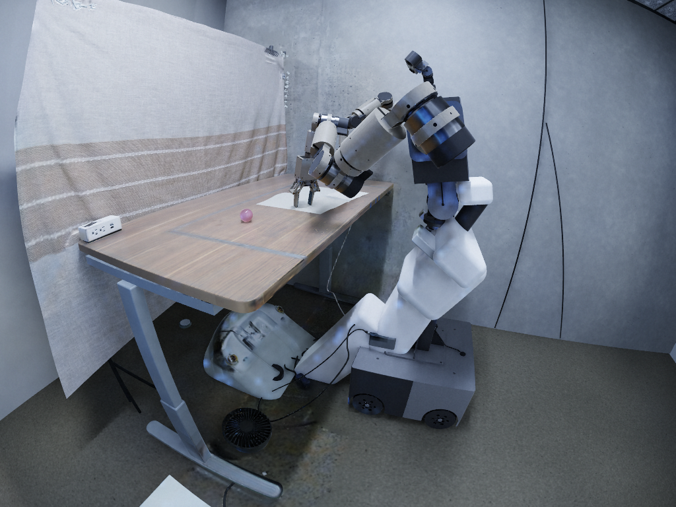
**Depth check: which is nearer the camera, the floor fan at (258,428) or the white power strip at (101,227)? Reply in plain English.**
The white power strip is nearer.

**Looking at this photo, what's the depth of the spot at (193,195)? Report lengths in cm. Reply in plain English.**
Roughly 121.3 cm from the viewpoint.

**The spot at (150,210) is how far from the camera? Report lengths in cm. Reply in plain English.**
Looks like 99.4 cm.

**Depth reading at the spot at (338,500)? Report lengths in cm. Reply in plain English.**
Roughly 81.7 cm from the viewpoint.

**Need depth of the spot at (123,189) from the camera. Report lengths in cm. Reply in plain English.**
About 85.4 cm.

